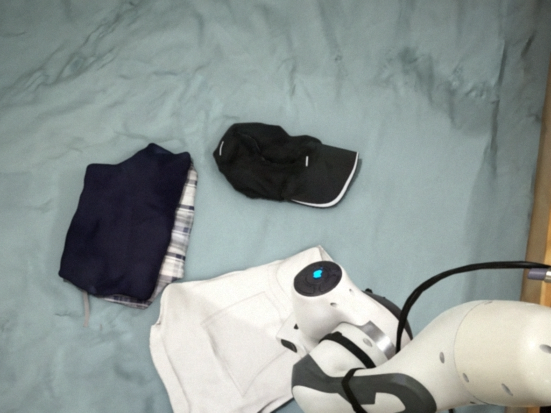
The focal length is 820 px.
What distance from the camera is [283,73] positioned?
1.663 meters

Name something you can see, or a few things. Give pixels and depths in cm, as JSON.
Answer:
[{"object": "black cap", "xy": [323, 169], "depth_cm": 153.3}, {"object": "dark navy garment", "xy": [130, 203], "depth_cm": 149.8}]

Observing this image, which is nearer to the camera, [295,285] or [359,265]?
[295,285]

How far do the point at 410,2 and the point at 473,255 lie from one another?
56.4cm

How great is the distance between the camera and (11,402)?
1.405 metres

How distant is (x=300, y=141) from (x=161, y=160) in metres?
0.265

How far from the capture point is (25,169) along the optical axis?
1.584 meters

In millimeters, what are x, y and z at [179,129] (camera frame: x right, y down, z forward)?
(-188, -151, 1616)

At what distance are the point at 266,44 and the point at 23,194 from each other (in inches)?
22.50

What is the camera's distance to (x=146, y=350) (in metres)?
1.441

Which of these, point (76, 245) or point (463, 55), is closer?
point (76, 245)

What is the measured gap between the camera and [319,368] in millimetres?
1035

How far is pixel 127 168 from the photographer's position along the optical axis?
1499 mm

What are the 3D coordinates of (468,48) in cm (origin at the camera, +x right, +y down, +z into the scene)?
(39.2, -32.1, 166.6)

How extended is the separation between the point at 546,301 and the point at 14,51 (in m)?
1.152

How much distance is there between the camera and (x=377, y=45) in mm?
1671

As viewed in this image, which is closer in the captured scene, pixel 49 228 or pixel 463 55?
pixel 49 228

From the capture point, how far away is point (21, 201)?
5.098 ft
